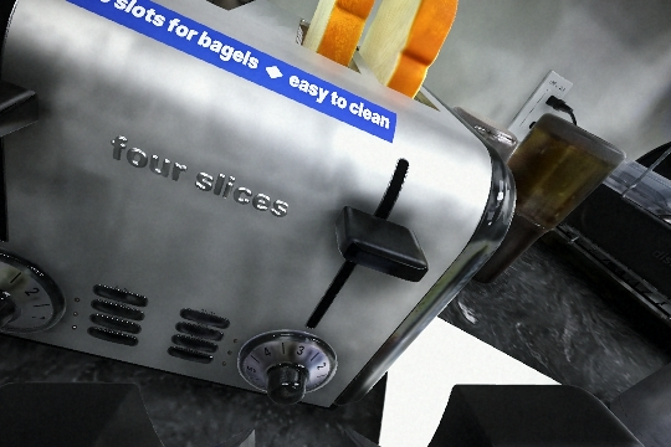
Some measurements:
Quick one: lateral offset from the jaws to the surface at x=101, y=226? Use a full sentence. To line the gripper up with the surface at x=101, y=226, it needs to move 80 millimeters left.
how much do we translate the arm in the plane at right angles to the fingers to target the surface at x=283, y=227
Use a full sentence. Centering the claw on the surface at x=283, y=227 means moving it 6 millimeters left and 80 millimeters up.
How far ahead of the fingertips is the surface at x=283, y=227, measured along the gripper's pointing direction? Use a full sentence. Measured along the approach axis, the fingertips are short of the surface at x=283, y=227 by 30 millimeters.
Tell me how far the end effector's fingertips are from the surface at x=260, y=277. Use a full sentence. From the end effector fingertips to the surface at x=260, y=277 it is 67 millimeters.
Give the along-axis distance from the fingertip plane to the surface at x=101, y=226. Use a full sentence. The axial distance from the jaws to the surface at x=101, y=226 is 31 millimeters.
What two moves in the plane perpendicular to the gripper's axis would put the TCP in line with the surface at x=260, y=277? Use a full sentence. In the gripper's own frame, pointing the fingers straight at the surface at x=260, y=277 calls for a shift of 18 millimeters left and 53 millimeters up.
